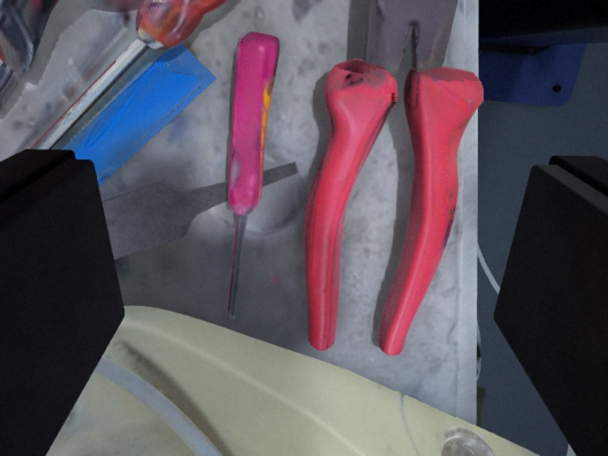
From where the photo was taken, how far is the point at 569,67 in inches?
41.50

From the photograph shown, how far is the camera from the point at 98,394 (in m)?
0.20

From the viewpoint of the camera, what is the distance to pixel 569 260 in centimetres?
5.2

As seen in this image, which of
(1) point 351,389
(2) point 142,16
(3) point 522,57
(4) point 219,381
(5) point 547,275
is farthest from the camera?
(3) point 522,57

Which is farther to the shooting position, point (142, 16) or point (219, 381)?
point (219, 381)

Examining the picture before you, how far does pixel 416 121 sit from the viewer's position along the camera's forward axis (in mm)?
175

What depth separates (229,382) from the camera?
215 millimetres

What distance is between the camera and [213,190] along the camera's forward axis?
207 mm

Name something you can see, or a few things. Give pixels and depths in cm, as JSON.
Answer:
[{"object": "red screwdriver", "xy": [169, 28], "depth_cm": 16.2}, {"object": "red handled pliers", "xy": [449, 100], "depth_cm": 16.4}, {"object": "blue strip", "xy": [108, 148], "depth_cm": 20.2}, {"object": "pink screwdriver", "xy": [246, 92], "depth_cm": 18.0}]

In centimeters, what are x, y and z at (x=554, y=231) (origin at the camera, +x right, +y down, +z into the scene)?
(3.1, 0.0, 5.5)

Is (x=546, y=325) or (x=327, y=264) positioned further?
(x=327, y=264)

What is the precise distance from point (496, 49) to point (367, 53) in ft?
3.37

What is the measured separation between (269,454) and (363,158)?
136mm

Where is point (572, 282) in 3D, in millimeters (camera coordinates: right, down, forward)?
(31, 6, 52)

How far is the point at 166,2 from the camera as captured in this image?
15.7 centimetres

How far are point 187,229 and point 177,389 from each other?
7.4cm

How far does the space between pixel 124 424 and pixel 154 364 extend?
0.03 meters

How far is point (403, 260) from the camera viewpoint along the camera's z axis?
0.21 metres
